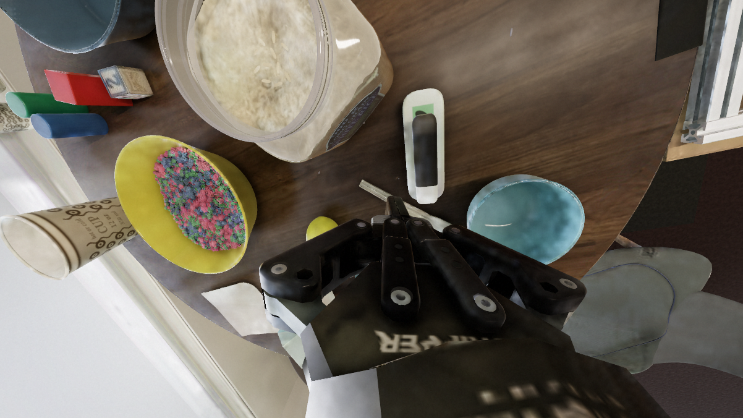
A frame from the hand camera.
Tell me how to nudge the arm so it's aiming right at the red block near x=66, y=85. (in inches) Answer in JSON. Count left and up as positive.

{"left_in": 13.1, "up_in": 3.2}

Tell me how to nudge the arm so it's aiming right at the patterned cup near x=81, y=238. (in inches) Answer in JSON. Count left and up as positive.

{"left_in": 14.3, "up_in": -3.3}

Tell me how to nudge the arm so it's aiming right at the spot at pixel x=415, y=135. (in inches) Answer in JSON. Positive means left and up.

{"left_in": -0.9, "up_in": 1.7}

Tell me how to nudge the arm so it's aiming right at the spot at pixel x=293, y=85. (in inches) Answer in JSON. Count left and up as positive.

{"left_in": 2.5, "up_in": 3.1}

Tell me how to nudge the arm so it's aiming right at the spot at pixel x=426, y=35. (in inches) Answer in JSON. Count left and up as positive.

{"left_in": -1.6, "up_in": 4.7}

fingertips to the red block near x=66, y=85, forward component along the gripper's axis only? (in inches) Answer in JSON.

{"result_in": 5.4}

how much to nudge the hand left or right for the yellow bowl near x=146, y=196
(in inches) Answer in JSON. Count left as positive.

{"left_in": 12.0}

